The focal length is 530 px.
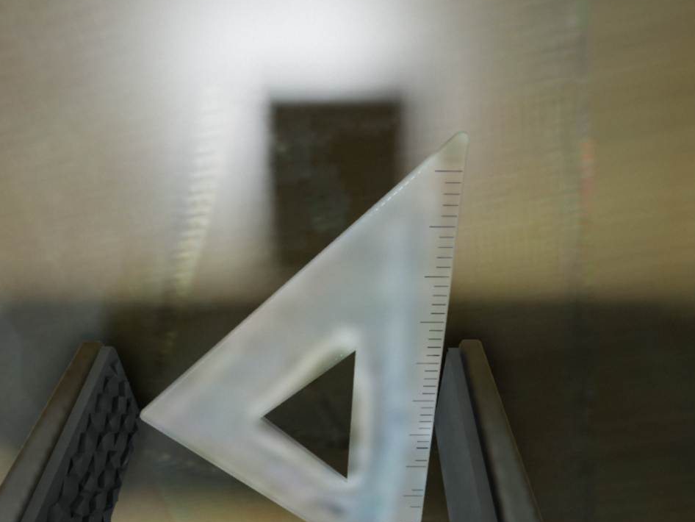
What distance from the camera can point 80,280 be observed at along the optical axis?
0.330 ft

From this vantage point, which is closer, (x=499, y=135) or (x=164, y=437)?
(x=499, y=135)

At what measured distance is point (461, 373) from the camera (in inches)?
3.83

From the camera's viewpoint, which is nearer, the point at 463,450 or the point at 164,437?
the point at 463,450

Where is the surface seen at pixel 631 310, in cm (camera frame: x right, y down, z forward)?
(5.6, 1.0, 10.6)

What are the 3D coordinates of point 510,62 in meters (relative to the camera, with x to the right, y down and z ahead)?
(0.025, -0.030, 0.083)

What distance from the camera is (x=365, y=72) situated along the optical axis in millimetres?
83

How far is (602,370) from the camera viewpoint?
0.11 metres

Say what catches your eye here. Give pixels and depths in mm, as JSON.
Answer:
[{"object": "clear triangle ruler", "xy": [405, 268], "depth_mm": 96}]

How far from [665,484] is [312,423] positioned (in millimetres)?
87

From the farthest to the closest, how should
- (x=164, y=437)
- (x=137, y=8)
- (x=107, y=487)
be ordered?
1. (x=164, y=437)
2. (x=107, y=487)
3. (x=137, y=8)

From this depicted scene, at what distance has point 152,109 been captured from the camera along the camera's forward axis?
0.280 ft

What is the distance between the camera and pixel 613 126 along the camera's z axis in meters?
0.09

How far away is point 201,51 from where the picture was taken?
0.266ft

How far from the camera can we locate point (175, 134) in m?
0.09

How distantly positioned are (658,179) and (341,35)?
0.06 metres

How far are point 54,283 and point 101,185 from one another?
0.02m
